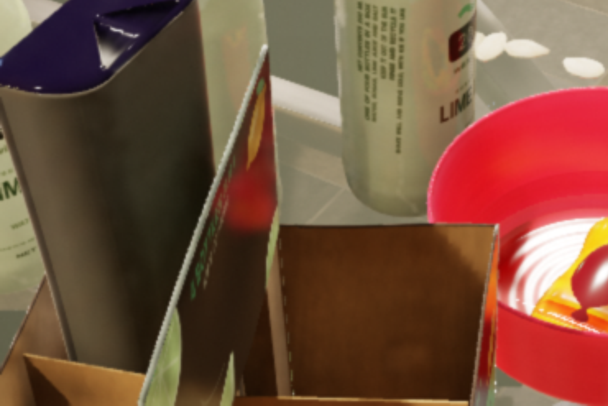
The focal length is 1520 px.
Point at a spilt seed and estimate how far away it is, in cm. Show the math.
Position in the image: (579, 69)
Edges: (565, 68), (604, 68)
Size in pixels = 604 − 565 = 39 px
True size ≈ 1.6 cm
Distance = focal length × true size / size in pixels = 1520 × 1.6 / 39 = 62.4 cm
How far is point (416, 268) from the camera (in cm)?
39.3
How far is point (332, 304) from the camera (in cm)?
40.0
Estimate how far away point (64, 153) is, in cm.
31.1
